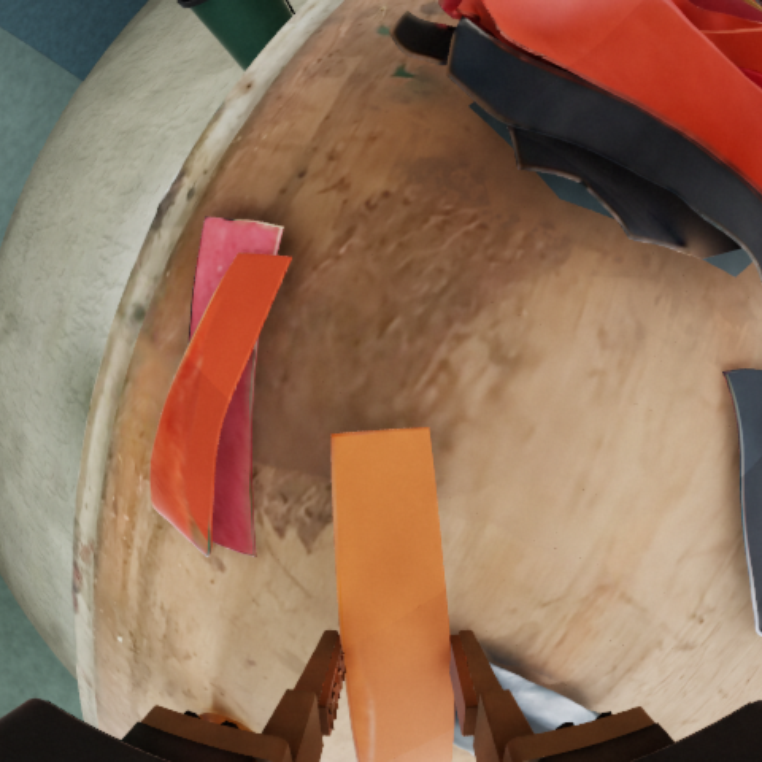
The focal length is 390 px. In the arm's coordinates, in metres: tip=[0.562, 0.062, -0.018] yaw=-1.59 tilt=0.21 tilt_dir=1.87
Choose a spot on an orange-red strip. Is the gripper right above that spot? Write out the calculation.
Orange-red strip: at (246, 307)
Where the gripper would land: (419, 590)
Gap right in the picture ≈ -0.066 m
Gap up in the picture ≈ 0.113 m
Picture right, in the arm's axes = (cos(yaw), sin(yaw)) = (cos(-1.59), sin(-1.59)) = (-0.019, -1.000)
Picture up, in the arm's axes = (-sin(yaw), cos(yaw)) = (1.000, -0.019)
Move = gap right · picture right + gap up · picture up = -0.066 · (-0.019, -1.000) + 0.113 · (1.000, -0.019) = (0.114, 0.064) m
New position = tip + move = (0.562, 0.062) + (0.114, 0.064) = (0.676, 0.126) m
Length of the move = √(0.114² + 0.064²) = 0.131 m
Lined up (within 0.02 m)? 0.131 ≥ 0.02, so no
